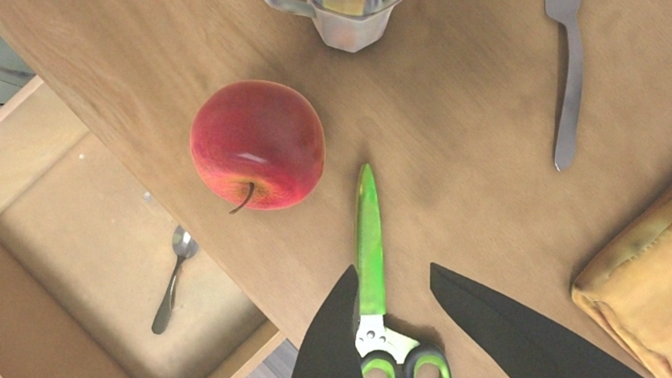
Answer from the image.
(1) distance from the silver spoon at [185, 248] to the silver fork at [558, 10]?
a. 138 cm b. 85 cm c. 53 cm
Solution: c
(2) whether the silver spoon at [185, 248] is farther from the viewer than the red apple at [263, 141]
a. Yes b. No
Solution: a
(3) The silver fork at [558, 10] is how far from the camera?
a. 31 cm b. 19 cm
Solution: b
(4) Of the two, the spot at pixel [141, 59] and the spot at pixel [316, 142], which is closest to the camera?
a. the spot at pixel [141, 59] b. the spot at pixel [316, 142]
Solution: b
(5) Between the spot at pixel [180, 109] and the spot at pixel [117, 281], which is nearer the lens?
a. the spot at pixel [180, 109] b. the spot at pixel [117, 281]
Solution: a
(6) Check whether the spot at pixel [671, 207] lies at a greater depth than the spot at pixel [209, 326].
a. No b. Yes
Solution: a
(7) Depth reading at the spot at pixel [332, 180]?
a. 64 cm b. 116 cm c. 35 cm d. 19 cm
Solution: d
